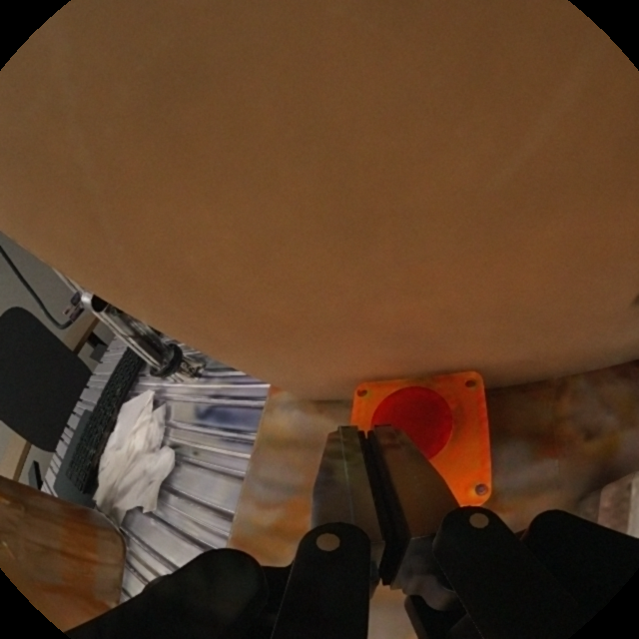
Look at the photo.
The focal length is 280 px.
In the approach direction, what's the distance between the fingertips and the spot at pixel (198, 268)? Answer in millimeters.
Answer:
14 mm
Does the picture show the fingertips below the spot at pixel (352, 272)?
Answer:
yes
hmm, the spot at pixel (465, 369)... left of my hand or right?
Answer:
right
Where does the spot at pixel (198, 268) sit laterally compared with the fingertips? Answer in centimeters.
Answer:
4.7 cm left
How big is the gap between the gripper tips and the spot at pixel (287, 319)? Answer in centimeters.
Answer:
5.4 cm
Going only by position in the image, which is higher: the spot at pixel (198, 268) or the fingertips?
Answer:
the spot at pixel (198, 268)
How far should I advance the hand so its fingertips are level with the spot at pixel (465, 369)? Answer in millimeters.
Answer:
73 mm
